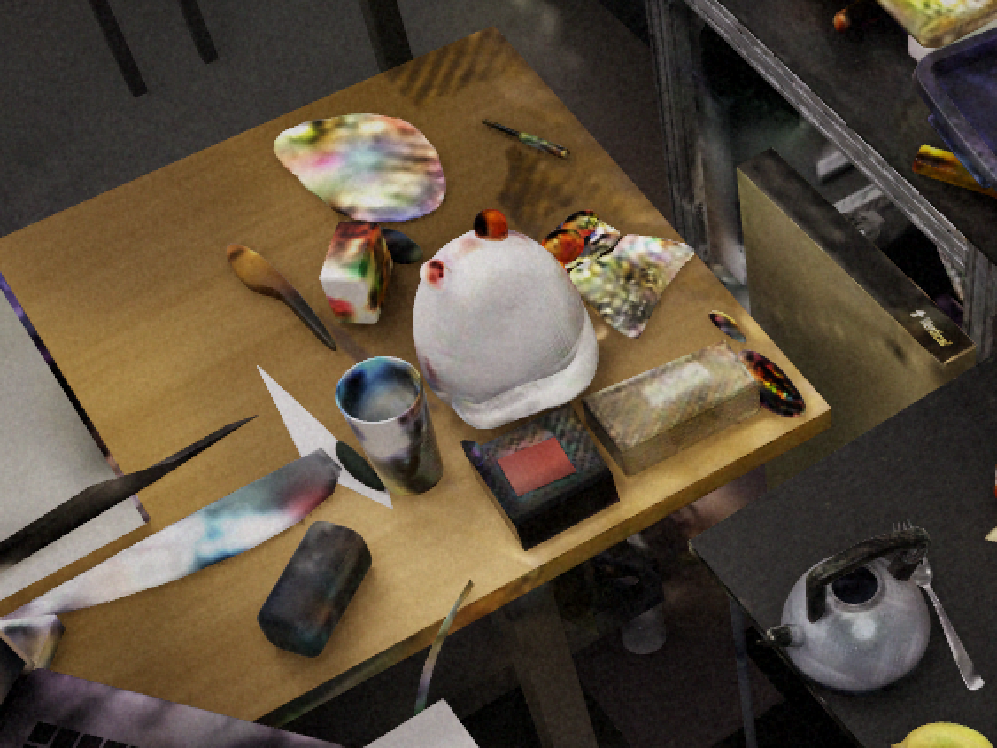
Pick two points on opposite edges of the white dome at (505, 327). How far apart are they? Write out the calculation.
True size ≈ 19.8 cm
Edge pixels: (504, 425), (507, 223)
Size in pixels = √((507 − 504)² + (425 − 223)²) = 202 px
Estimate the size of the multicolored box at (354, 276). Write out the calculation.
True size ≈ 11.4 cm
Edge pixels: (341, 322), (372, 221)
Size in pixels = √((372 − 341)² + (322 − 221)²) = 106 px
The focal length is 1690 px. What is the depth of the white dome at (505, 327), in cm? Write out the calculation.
Distance from the camera = focal length × true size / size in pixels = 1690 × 19.8 / 202 = 165.7 cm
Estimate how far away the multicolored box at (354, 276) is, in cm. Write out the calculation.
Distance from the camera = focal length × true size / size in pixels = 1690 × 11.4 / 106 = 181.8 cm
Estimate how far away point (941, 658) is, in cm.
159.8
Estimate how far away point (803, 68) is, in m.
1.963
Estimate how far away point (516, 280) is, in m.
1.632
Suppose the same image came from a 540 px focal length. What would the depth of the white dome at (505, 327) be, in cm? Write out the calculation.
Distance from the camera = focal length × true size / size in pixels = 540 × 19.8 / 202 = 52.9 cm
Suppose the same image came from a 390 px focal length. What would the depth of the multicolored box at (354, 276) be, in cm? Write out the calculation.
Distance from the camera = focal length × true size / size in pixels = 390 × 11.4 / 106 = 41.9 cm
